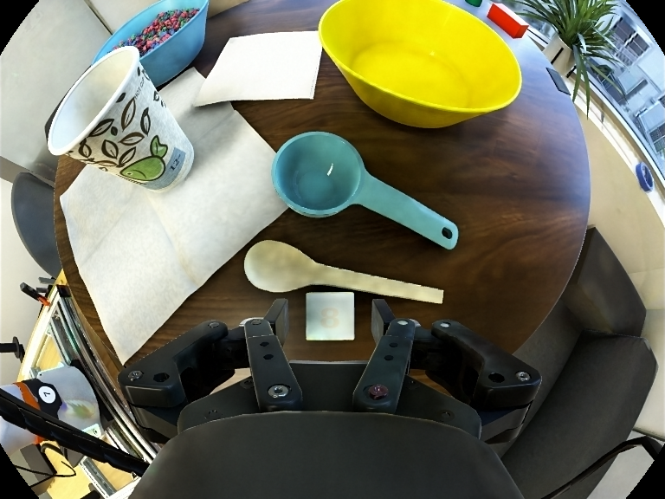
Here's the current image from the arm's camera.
Input: Please tell me the depth of the point at (558,423) as seen from the camera.
a. 1026 mm b. 578 mm
Output: b
Input: Please tell me the depth of the paper cup at (107,120) as seen from the camera.
a. 415 mm b. 100 mm c. 203 mm
Output: b
Input: Please tell me the depth of the yellow bowl at (420,47) as seen from the camera.
a. 309 mm b. 157 mm c. 220 mm
Output: c
Input: Please tell me the depth of the white napkin at (278,57) as seen from the camera.
a. 77 mm b. 229 mm c. 159 mm d. 111 mm
Output: b
Input: Please tell me the depth of the toy block at (326,314) as seen from the camera.
a. 21 mm b. 41 mm c. 157 mm d. 80 mm
Output: c
Input: Please tell me the depth of the point at (513,386) as seen from the camera.
a. 118 mm b. 14 mm c. 29 mm d. 58 mm
Output: d
Input: Camera-wise, the potted green plant at (561,58) or the teal scoop at (300,172), which is closer?
a. the teal scoop b. the potted green plant
Output: a
